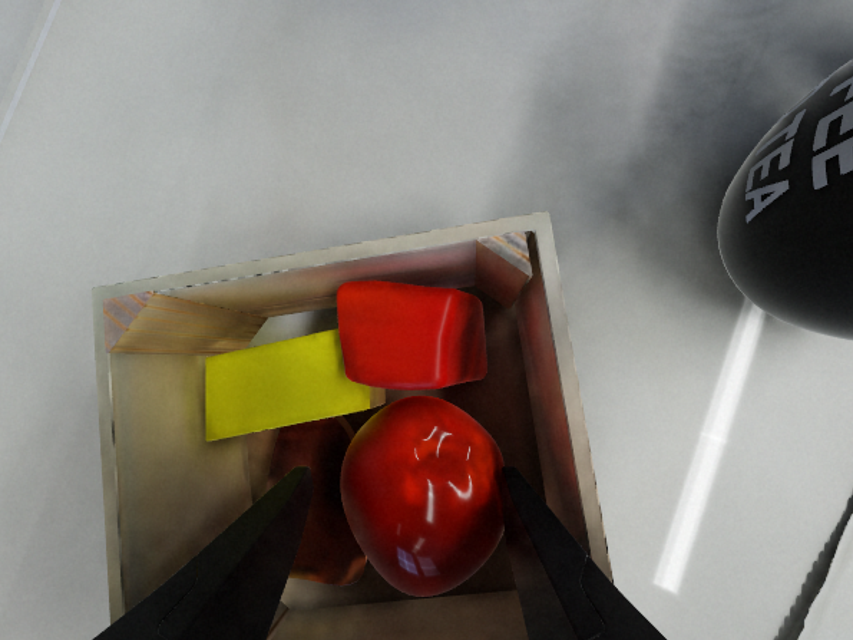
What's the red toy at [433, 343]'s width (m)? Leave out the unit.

0.034

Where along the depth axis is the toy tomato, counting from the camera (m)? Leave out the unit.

0.099

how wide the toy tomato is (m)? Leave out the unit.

0.051

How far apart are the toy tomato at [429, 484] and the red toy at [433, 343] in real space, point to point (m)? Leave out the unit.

0.041

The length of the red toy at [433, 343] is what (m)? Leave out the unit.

0.054

